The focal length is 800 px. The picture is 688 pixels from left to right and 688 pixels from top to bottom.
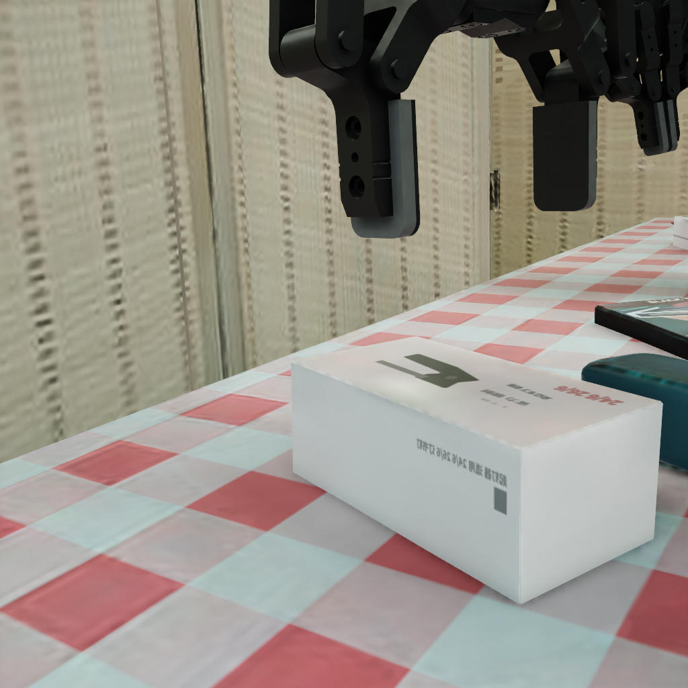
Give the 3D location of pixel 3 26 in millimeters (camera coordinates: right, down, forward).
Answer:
(-206, -192, 482)

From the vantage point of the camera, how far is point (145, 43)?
1.895 ft

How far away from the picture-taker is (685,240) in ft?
2.955

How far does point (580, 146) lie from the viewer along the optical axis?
0.913ft

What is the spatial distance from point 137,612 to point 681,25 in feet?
1.868

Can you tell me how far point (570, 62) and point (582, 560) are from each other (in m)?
0.163

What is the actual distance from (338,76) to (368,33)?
31 mm

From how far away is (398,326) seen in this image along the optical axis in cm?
58.4

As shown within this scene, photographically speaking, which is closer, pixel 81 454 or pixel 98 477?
pixel 98 477

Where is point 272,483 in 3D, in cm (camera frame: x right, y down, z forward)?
(-2.9, 5.6, 32.0)

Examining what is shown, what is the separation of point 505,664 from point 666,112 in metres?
0.508

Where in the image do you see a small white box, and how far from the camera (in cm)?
(445,418), 24.4 cm

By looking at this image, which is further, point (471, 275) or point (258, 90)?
point (471, 275)

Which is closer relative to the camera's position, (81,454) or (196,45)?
(81,454)

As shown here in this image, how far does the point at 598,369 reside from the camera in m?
0.339

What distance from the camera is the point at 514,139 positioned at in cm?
140.3

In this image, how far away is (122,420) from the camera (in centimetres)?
40.4

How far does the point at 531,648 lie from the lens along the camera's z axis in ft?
0.686
